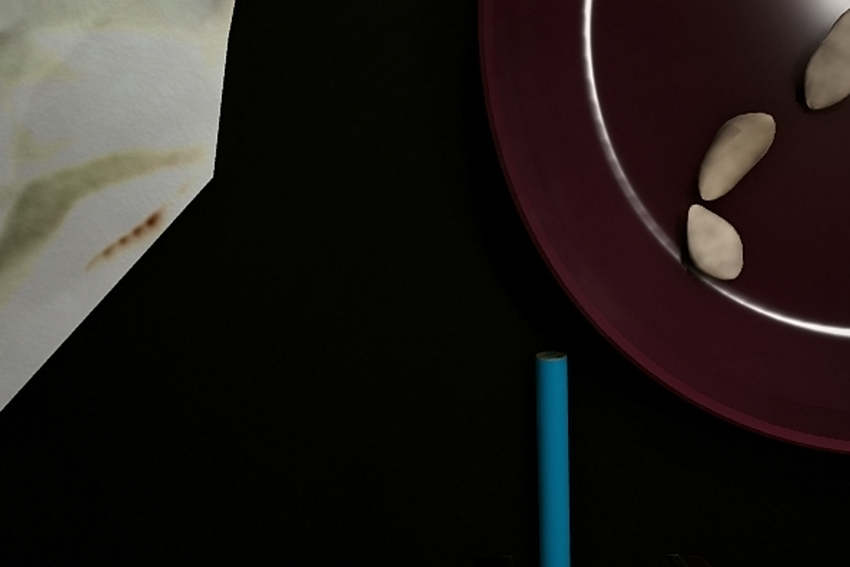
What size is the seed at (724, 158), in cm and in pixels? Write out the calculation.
Physical span ≈ 2.0 cm
Edges: (698, 187), (767, 114)
Span in the image = √((767 − 698)² + (187 − 114)²) = 100 px
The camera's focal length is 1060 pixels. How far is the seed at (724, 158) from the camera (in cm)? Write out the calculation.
Distance = focal length × physical span ÷ span in the image = 1060 × 2.0 ÷ 100 = 21.2 cm
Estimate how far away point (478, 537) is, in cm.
25.9
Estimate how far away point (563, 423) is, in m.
0.24
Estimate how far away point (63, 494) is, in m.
0.26
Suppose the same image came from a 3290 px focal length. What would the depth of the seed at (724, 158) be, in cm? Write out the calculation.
Distance = focal length × physical span ÷ span in the image = 3290 × 2.0 ÷ 100 = 65.8 cm
